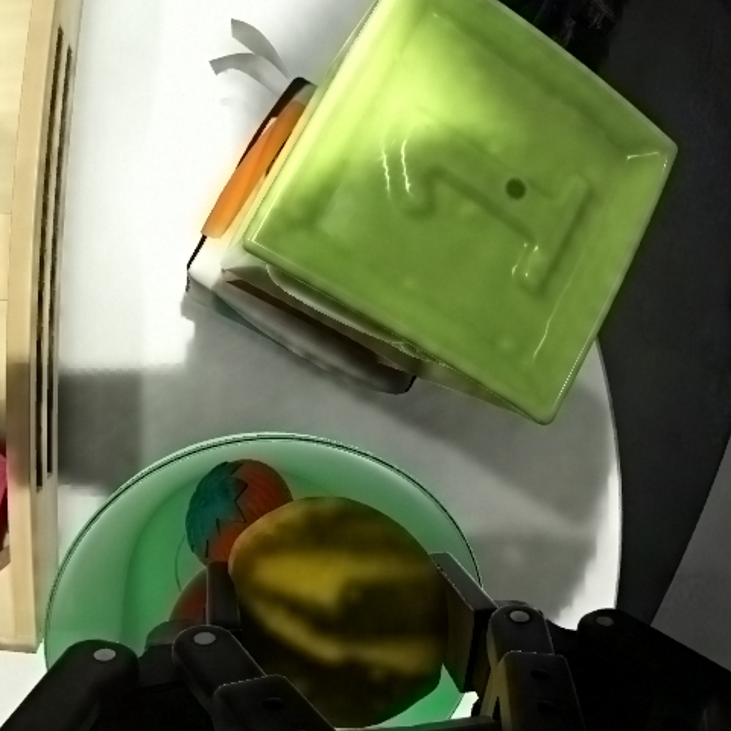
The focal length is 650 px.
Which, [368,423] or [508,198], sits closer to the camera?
[508,198]

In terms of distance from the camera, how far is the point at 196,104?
9.97 inches

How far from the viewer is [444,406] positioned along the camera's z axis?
0.295 metres

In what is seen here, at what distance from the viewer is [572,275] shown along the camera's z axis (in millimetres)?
98

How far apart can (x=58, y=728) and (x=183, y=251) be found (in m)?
0.209

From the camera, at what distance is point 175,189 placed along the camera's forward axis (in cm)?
25.4

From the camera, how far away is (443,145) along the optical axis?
0.294 ft

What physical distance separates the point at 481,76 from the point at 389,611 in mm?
103

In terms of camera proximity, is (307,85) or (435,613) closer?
(435,613)

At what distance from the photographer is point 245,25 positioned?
0.701ft

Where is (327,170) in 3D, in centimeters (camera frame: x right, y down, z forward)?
(-0.4, -2.6, 8.6)

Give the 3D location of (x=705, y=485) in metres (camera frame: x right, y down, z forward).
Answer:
(0.753, 0.233, 1.287)

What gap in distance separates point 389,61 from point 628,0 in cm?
138.1

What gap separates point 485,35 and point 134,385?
210 mm

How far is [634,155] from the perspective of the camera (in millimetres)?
100

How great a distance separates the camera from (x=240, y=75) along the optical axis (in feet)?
0.843

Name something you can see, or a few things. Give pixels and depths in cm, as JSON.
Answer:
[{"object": "yellow-green block", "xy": [491, 169], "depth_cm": 9.2}]
